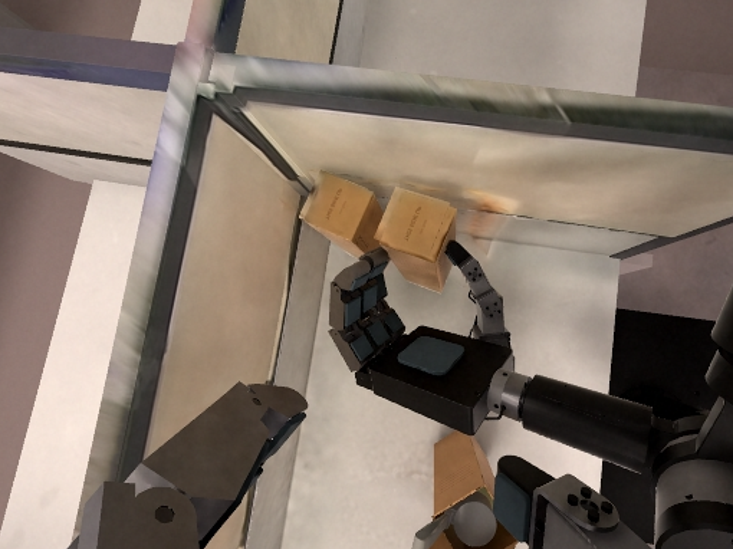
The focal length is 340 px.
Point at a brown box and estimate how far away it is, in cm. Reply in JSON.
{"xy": [401, 230], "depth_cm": 34.8}
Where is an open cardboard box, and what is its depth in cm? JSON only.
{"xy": [464, 477], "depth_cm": 38.7}
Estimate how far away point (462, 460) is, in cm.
43.4
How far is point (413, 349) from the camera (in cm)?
37.0
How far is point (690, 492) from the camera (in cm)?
18.4
